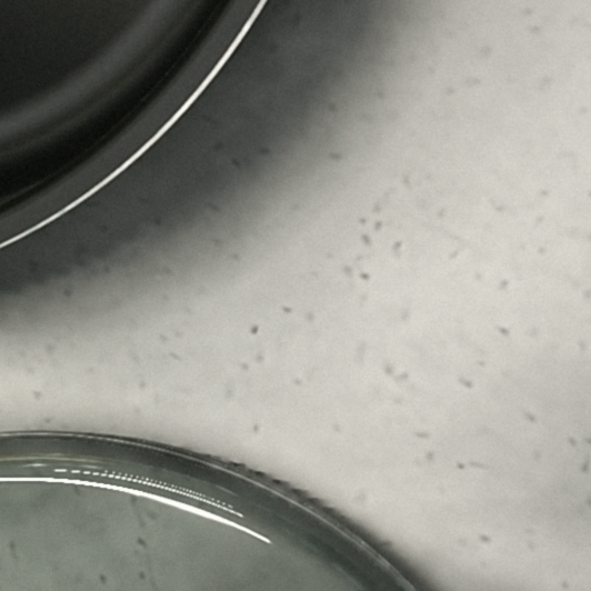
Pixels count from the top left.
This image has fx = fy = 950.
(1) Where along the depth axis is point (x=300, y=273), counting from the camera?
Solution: ~261 millimeters.
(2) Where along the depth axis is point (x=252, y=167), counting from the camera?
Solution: ~256 millimeters.
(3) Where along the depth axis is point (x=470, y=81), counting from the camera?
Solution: ~244 millimeters.
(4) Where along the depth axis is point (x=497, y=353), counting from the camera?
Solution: ~258 millimeters.
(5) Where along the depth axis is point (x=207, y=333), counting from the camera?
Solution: ~268 millimeters.
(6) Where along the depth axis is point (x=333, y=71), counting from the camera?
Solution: ~248 millimeters.
